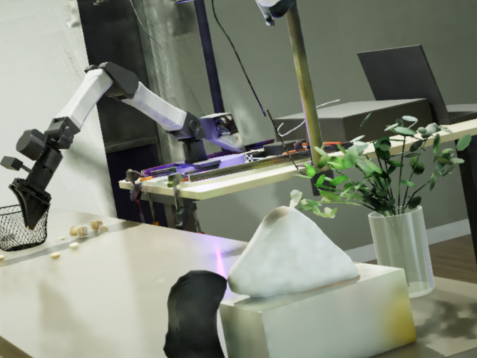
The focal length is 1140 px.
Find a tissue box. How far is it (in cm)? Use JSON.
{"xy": [326, 334], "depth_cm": 146.9}
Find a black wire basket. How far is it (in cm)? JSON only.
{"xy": [21, 247], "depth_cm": 307.3}
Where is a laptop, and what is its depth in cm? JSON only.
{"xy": [400, 76], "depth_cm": 350.4}
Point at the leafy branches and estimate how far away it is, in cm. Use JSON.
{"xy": [383, 184], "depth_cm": 180.6}
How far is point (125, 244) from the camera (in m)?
2.847
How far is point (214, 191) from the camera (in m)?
2.949
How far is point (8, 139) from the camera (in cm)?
447.9
